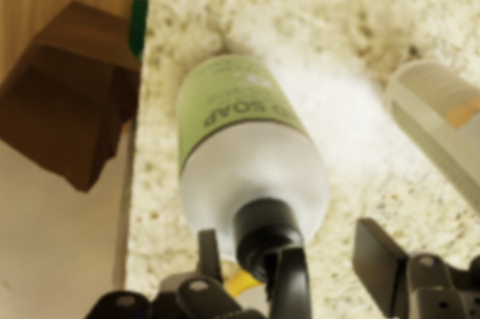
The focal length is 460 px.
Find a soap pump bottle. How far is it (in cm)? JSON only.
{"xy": [225, 158], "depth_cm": 17.5}
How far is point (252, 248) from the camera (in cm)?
16.1
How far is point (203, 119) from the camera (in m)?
0.21
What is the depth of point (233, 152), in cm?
17.4
